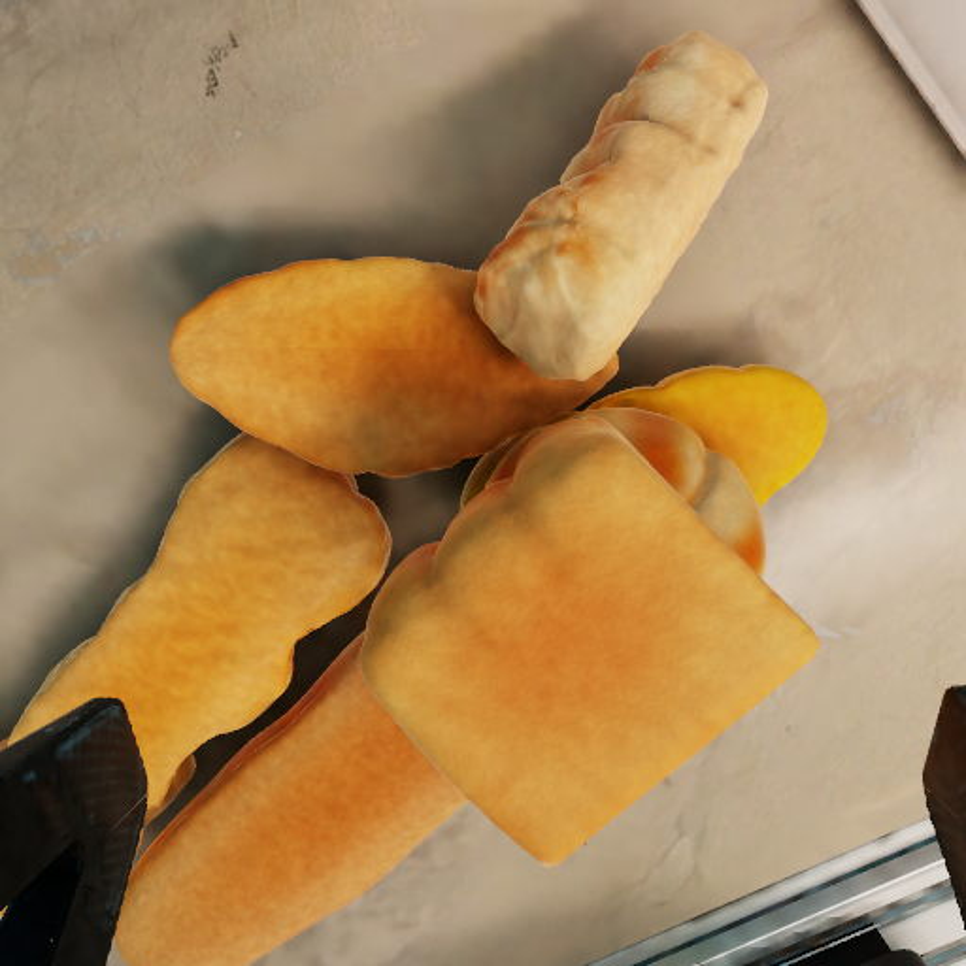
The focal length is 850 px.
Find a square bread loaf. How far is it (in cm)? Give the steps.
Location: (589, 621)
Edge pixels: (436, 767), (703, 520)
Apparent size = √((703 − 436)² + (767 − 520)²) = 364 px
Physical size ≈ 8.4 cm
Distance from the camera = focal length × physical size / apparent size = 850 × 8.4 / 364 = 19.6 cm
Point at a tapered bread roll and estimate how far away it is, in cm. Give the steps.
Location: (336, 331)
Edge pixels: (172, 366), (618, 366)
Apparent size = 618 − 172 = 446 px
Physical size ≈ 14.1 cm
Distance from the camera = focal length × physical size / apparent size = 850 × 14.1 / 446 = 26.9 cm
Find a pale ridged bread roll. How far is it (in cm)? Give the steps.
Location: (525, 289)
Edge pixels: (513, 354), (742, 56)
Apparent size = √((742 − 513)² + (354 − 56)²) = 376 px
Physical size ≈ 10.4 cm
Distance from the camera = focal length × physical size / apparent size = 850 × 10.4 / 376 = 23.5 cm
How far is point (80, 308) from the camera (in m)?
0.297
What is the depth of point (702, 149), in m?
0.228
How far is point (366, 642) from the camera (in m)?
0.202
